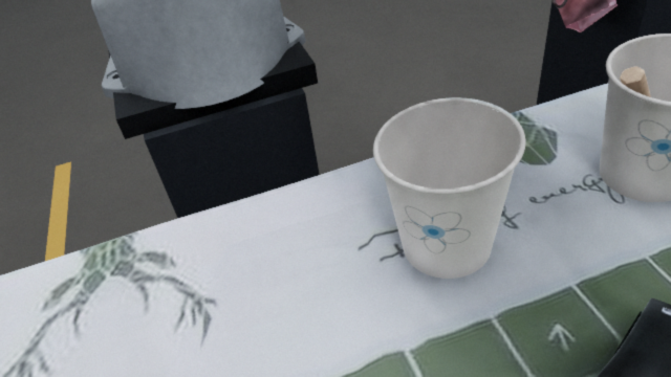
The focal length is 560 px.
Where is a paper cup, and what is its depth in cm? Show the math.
Position in the image: (473, 167)
Endpoints: (410, 262), (465, 98)
Apparent size = √((465 − 410)² + (262 − 98)²) = 173 px
Actual size ≈ 9.7 cm
Distance from the camera = focal length × actual size ÷ apparent size = 560 × 9.7 ÷ 173 = 31.4 cm
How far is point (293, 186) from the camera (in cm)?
39.0
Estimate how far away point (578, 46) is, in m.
0.672
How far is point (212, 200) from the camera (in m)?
0.519
